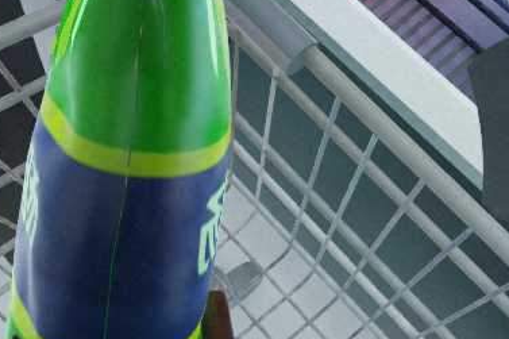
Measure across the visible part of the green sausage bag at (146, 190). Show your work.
Real size ≈ 3.8 cm
Edges: (25, 173), (224, 202)
Apparent size = √((224 − 25)² + (202 − 173)²) = 201 px
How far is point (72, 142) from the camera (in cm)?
14.3
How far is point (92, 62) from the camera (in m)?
0.14
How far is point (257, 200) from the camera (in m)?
0.55
